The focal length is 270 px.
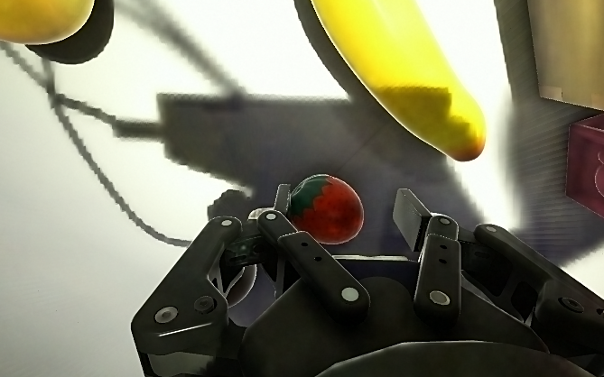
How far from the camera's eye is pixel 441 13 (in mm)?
135

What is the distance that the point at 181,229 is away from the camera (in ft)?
0.683

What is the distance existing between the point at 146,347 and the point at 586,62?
0.195 metres

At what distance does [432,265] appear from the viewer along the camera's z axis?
0.283 feet

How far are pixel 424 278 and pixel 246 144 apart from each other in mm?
131

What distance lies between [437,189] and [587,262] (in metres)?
0.147

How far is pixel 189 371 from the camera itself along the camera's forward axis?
0.074 m

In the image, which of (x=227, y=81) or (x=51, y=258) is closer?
(x=227, y=81)

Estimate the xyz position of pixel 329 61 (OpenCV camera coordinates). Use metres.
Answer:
(0.015, -0.070, 0.149)

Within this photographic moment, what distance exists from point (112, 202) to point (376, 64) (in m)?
0.198

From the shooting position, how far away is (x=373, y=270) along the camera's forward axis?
9.3 cm

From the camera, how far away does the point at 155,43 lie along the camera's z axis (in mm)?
151

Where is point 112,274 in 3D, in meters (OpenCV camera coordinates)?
(-0.159, 0.073, 0.234)

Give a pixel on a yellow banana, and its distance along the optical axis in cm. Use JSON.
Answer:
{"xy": [409, 92], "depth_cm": 11.8}

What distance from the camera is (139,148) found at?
17.9cm

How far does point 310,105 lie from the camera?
6.31 inches

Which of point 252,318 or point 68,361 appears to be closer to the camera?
point 252,318

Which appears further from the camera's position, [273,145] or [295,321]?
[273,145]
